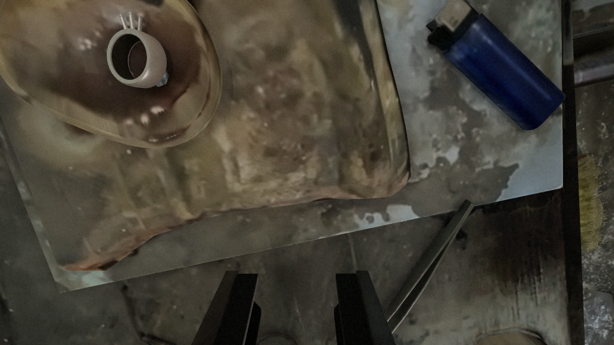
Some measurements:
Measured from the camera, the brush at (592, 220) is 28 cm away.
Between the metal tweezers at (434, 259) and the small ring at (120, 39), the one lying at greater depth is the metal tweezers.
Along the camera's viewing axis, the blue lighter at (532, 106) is 15 cm out.
